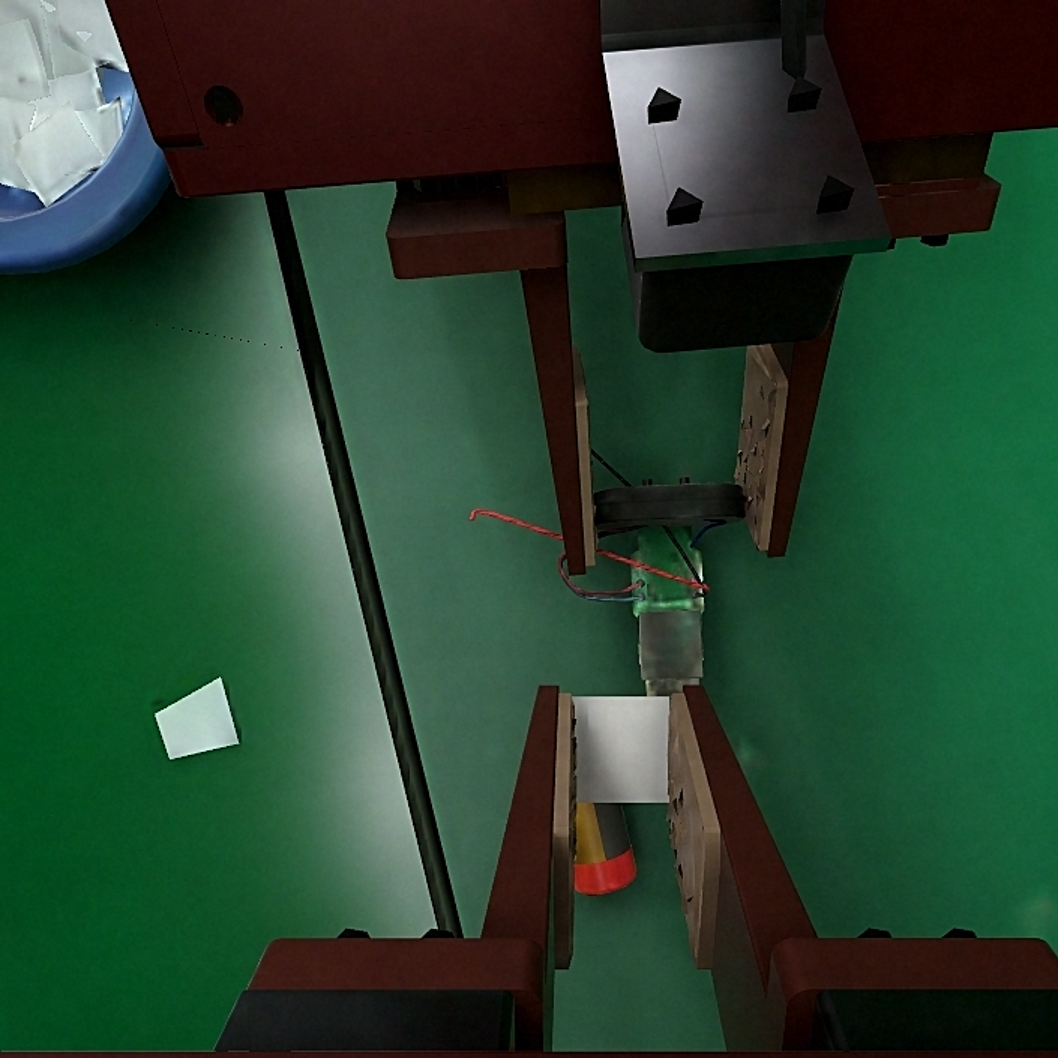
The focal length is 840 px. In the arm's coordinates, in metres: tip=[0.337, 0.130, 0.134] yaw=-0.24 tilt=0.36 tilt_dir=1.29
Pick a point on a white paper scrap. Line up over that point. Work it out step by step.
White paper scrap: at (188, 722)
Where the gripper would land: (602, 700)
Gap right in the image ~ -0.104 m
Gap up in the image ~ -0.005 m
Image right, in the arm's axes = (cos(yaw), sin(yaw)) = (cos(-0.24), sin(-0.24)) = (0.971, -0.238)
Image up, in the arm's axes = (-sin(yaw), cos(yaw)) = (0.238, 0.971)
Move = gap right * image right + gap up * image up = -0.104 * (0.971, -0.238) + (-0.005) * (0.238, 0.971) = (-0.102, 0.020) m
Goal = tip + move = (0.337, 0.130) + (-0.102, 0.020) = (0.235, 0.150) m
Distance to move = sqrt((-0.102)**2 + 0.020**2) = 0.104 m
Lined up already (within 0.02 m)? 0.104 >= 0.02, so no
